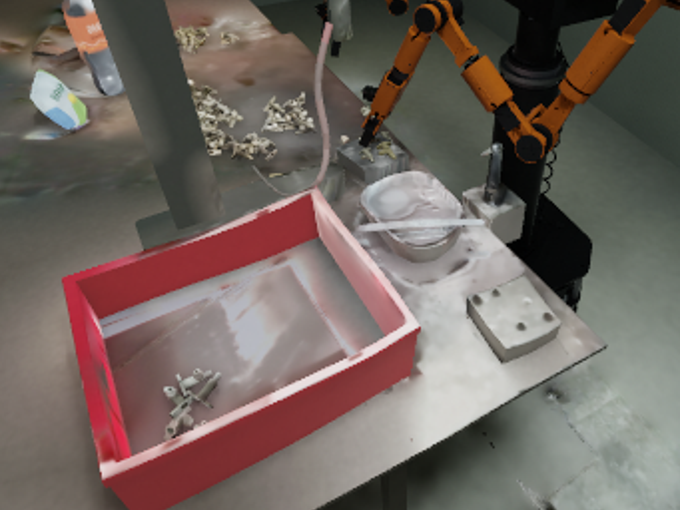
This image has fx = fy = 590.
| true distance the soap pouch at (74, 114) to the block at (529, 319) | 4.2 feet. |
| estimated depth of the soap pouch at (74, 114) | 5.4 feet. |
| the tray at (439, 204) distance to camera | 4.2 feet. |
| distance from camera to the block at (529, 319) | 3.4 feet. |
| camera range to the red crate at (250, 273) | 3.9 feet. |
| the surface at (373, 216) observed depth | 4.1 feet. |
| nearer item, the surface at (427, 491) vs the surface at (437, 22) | The surface at (437, 22). |
